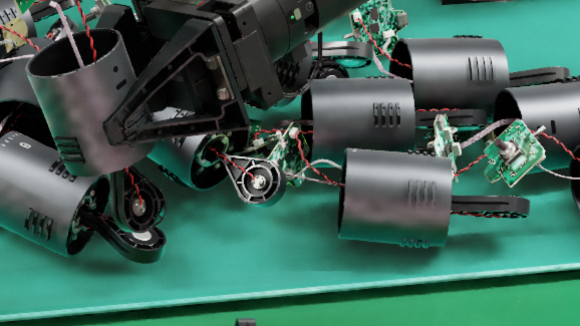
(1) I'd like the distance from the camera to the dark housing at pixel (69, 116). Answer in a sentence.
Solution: The distance from the camera to the dark housing at pixel (69, 116) is 137 centimeters.
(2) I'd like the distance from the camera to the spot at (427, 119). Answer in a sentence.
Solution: The distance from the camera to the spot at (427, 119) is 158 centimeters.
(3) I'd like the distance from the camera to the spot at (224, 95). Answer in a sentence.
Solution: The distance from the camera to the spot at (224, 95) is 140 centimeters.
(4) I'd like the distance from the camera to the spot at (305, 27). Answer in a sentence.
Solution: The distance from the camera to the spot at (305, 27) is 146 centimeters.
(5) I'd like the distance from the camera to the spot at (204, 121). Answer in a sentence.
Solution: The distance from the camera to the spot at (204, 121) is 141 centimeters.
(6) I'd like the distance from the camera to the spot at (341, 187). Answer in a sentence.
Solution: The distance from the camera to the spot at (341, 187) is 153 centimeters.
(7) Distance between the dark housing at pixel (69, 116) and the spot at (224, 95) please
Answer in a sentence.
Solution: The spot at (224, 95) lies at a distance from the dark housing at pixel (69, 116) of about 9 centimeters.
